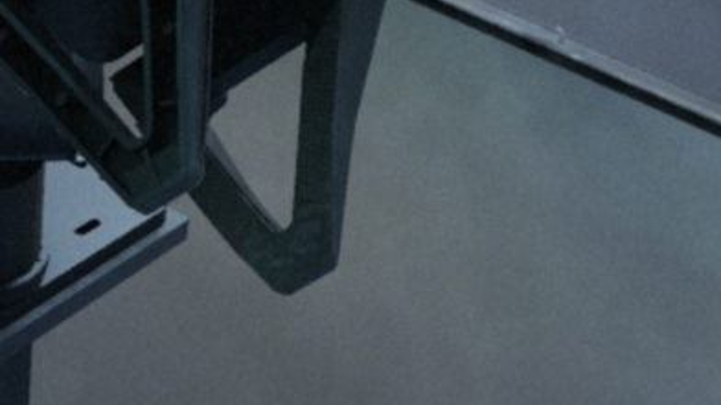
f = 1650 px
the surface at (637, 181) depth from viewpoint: 0.971 metres
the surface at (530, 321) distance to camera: 1.068 metres
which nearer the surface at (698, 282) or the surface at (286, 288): the surface at (286, 288)
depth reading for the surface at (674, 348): 1.010 metres
